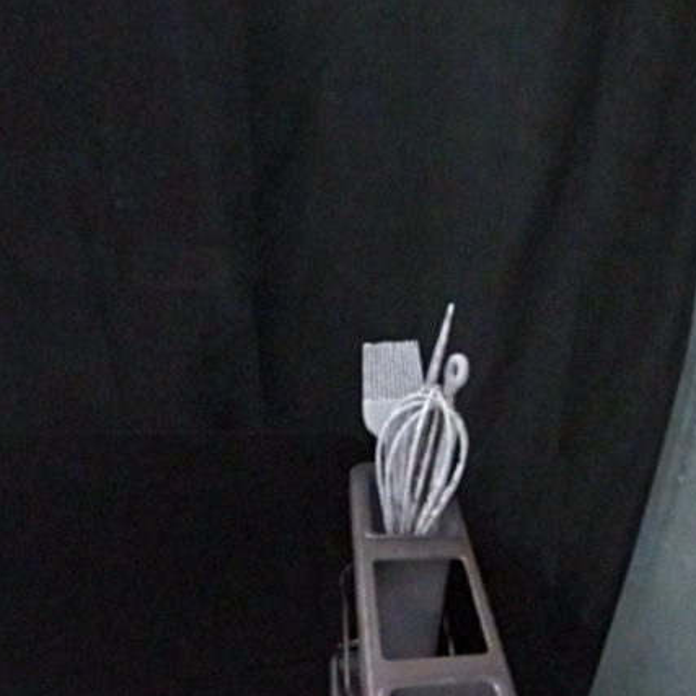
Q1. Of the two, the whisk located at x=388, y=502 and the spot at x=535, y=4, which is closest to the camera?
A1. the whisk located at x=388, y=502

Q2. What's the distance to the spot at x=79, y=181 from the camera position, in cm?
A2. 83.0 cm

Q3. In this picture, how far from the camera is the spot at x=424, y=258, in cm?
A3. 72.7 cm

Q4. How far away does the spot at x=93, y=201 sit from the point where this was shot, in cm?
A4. 83.6 cm

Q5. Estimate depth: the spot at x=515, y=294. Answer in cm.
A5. 67.6 cm

